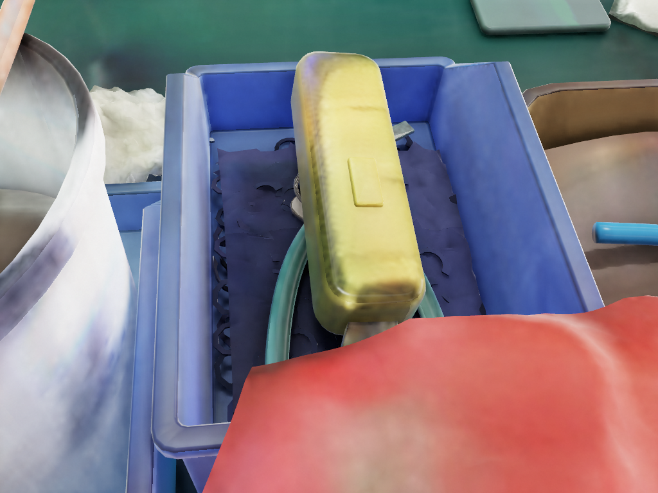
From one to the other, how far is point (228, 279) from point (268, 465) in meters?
0.148

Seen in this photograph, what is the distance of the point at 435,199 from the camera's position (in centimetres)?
31.3

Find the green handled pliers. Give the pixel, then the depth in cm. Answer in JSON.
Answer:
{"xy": [273, 352], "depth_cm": 24.3}

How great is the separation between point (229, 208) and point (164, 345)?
0.119 metres

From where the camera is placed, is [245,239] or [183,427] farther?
[245,239]

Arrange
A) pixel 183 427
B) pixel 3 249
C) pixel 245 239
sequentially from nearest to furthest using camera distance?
pixel 183 427, pixel 3 249, pixel 245 239

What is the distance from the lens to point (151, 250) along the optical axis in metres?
0.210

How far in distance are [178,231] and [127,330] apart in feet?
0.107

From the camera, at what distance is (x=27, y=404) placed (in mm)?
154

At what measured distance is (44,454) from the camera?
168 millimetres

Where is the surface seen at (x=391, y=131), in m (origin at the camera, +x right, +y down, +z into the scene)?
(0.025, -0.046, 0.274)

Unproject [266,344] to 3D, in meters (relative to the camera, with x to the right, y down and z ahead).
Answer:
(-0.022, 0.035, 0.247)

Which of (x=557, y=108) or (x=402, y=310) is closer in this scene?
(x=402, y=310)

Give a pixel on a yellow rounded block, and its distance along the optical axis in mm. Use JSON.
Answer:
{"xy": [350, 216], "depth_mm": 246}

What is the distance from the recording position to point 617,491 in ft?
0.401

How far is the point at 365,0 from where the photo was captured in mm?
415

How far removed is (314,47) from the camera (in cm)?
38.7

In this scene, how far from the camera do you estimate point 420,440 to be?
13.0cm

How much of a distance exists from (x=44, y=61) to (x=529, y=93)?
187 mm
